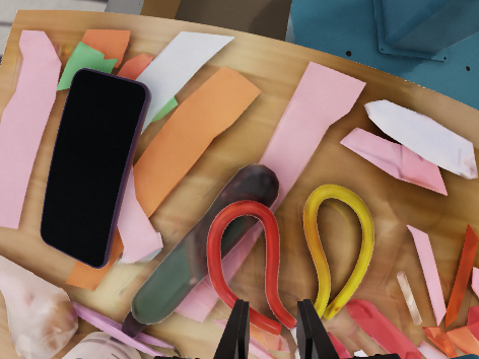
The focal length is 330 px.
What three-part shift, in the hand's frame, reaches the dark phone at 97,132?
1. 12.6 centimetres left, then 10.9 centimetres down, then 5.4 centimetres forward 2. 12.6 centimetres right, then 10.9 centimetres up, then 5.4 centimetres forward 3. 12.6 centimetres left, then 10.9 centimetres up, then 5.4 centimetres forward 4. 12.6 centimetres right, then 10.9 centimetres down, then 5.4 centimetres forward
3.
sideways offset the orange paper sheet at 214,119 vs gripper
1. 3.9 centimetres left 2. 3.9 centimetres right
1.
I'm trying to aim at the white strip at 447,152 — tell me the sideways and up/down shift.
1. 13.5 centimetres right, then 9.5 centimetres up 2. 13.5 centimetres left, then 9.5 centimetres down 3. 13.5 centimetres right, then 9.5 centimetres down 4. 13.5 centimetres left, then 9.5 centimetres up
1.
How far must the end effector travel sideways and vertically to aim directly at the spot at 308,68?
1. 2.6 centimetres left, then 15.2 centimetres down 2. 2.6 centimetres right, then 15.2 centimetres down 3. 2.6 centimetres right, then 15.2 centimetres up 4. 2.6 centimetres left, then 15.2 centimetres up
3.
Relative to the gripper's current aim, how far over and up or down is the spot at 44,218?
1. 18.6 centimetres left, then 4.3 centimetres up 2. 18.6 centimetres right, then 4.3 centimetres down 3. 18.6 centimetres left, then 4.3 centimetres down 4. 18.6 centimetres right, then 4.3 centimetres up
1.
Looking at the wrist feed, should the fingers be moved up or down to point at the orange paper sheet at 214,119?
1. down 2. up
2.
